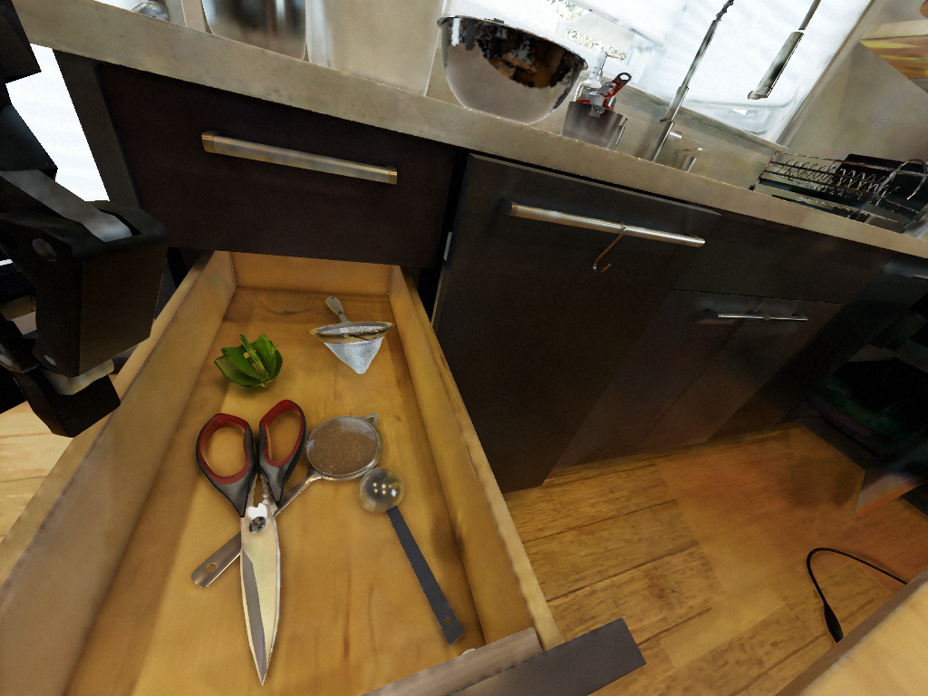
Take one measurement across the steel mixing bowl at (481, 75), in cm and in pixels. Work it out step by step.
Physical size ≈ 16.6 cm
Opposite edges: (441, 53), (570, 90)
Size in pixels = √((570 - 441)² + (90 - 53)²) = 134 px
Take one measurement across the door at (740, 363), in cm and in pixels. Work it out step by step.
Physical size ≈ 61.8 cm
Opposite edges: (653, 451), (804, 300)
Size in pixels = √((804 - 653)² + (451 - 300)²) = 214 px
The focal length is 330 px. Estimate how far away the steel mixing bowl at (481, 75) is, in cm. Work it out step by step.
Distance from the camera = focal length × physical size / size in pixels = 330 × 16.6 / 134 = 40.9 cm
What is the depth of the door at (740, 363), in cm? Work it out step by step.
Distance from the camera = focal length × physical size / size in pixels = 330 × 61.8 / 214 = 95.3 cm
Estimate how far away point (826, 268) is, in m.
0.779
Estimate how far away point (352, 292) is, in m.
0.584
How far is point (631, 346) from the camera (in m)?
0.646
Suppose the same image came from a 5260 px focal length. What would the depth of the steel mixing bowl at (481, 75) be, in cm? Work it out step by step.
Distance from the camera = focal length × physical size / size in pixels = 5260 × 16.6 / 134 = 651.6 cm
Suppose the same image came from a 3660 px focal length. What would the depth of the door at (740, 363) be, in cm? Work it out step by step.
Distance from the camera = focal length × physical size / size in pixels = 3660 × 61.8 / 214 = 1057.0 cm
